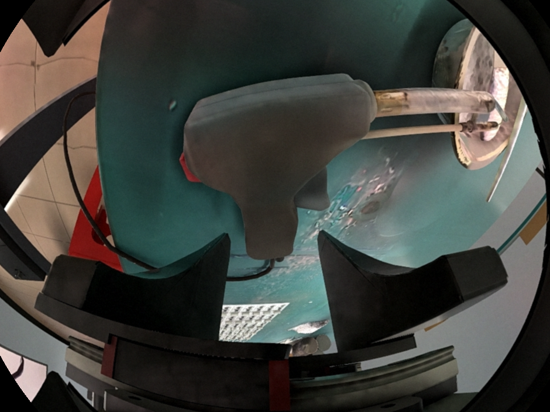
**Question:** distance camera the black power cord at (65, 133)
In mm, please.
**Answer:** About 154 mm.

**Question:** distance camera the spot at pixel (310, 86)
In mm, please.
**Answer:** About 81 mm.

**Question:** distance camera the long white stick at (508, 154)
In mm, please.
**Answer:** About 119 mm.

